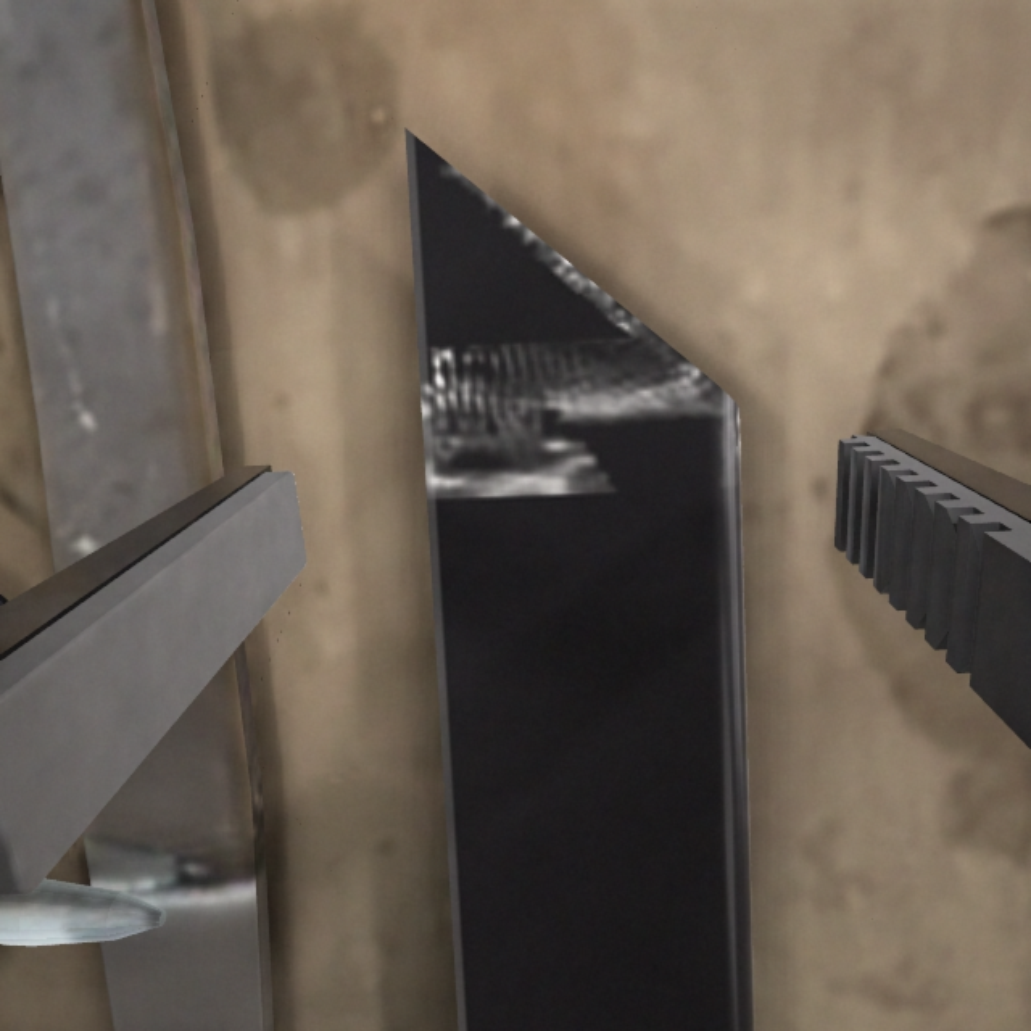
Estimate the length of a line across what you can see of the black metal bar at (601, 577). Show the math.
Actual size: about 4.2 cm
Edges: (431, 587), (744, 569)
Size in pixels = sqrt((744 - 431)^2 + (587 - 569)^2) = 314 px
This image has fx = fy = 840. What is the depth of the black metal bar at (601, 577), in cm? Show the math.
Distance from the camera = focal length * actual size / size in pixels = 840 * 4.2 / 314 = 11.2 cm
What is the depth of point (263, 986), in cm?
13.2
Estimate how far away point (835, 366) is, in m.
0.123
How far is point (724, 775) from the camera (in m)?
0.113
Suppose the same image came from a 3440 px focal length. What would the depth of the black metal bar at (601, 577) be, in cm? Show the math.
Distance from the camera = focal length * actual size / size in pixels = 3440 * 4.2 / 314 = 46.0 cm
